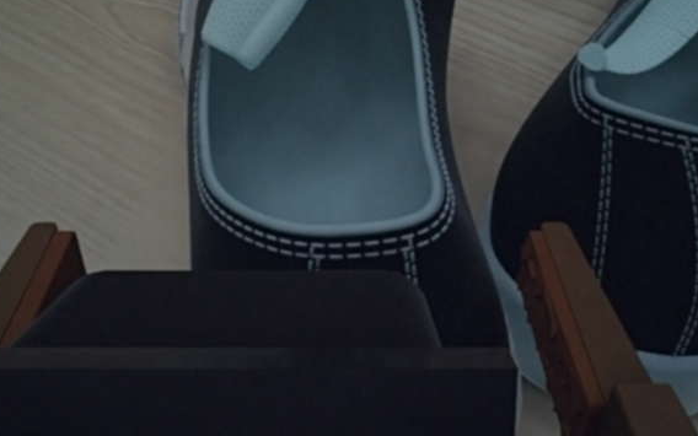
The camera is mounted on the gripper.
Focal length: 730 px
[INFO] depth reading for the surface at (282,202): 17.9 centimetres
[INFO] depth at the surface at (180,371): 3.1 centimetres
[INFO] camera-to-surface at (114,123) distance: 24.5 centimetres
[INFO] sensor-to-surface at (377,16) distance: 23.0 centimetres
